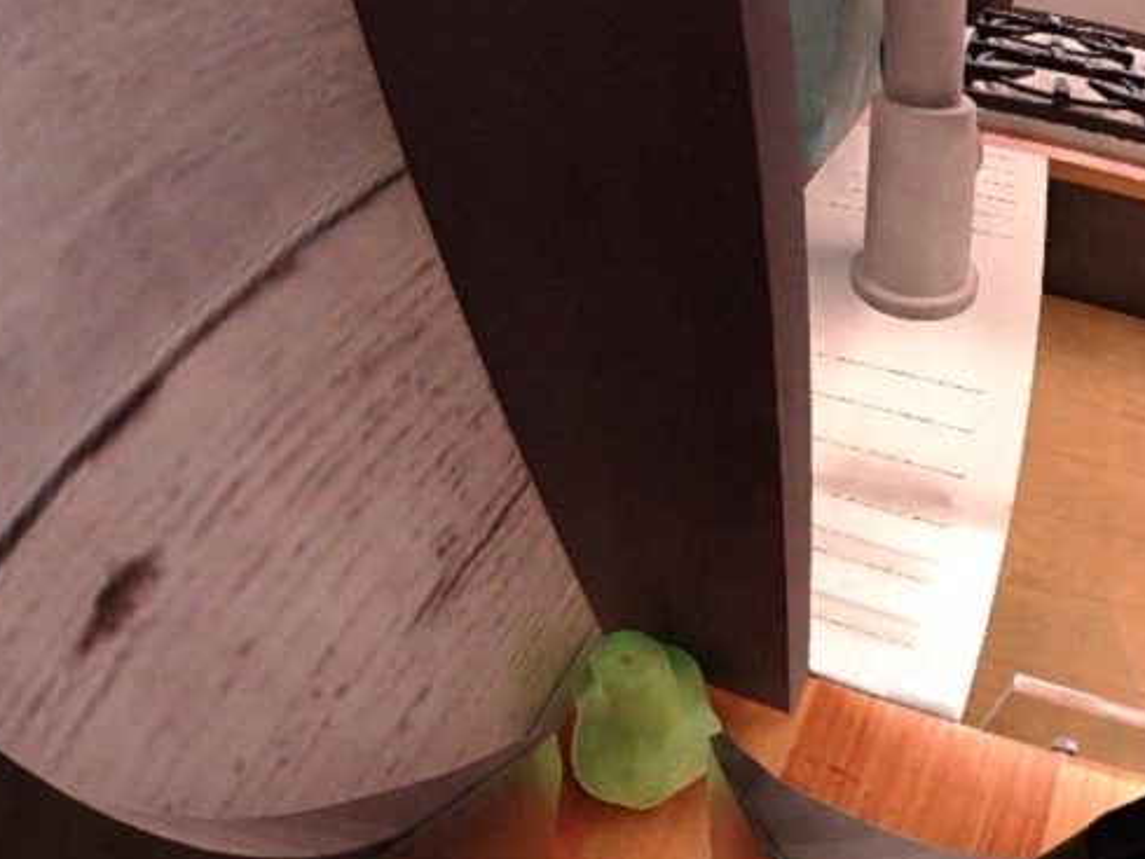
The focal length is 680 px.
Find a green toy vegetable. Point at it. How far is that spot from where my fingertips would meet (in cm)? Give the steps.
Where the fingertips would meet: pixel (632, 750), depth ≈ 11.2 cm
Green toy vegetable: pixel (633, 726), depth ≈ 11.8 cm
Forward = object depth − fingertip depth = 11.8 − 11.2 = 0.6 cm
Right of the fingertips ≈ 0.0 cm
Down from the fingertips ≈ -0.2 cm
Distance = √(forward² + right² + down²) = √(0.6² + 0.0² + (-0.2)²) = 0.6 cm
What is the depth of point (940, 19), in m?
0.16
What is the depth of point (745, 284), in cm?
6.4
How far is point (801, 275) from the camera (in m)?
0.07
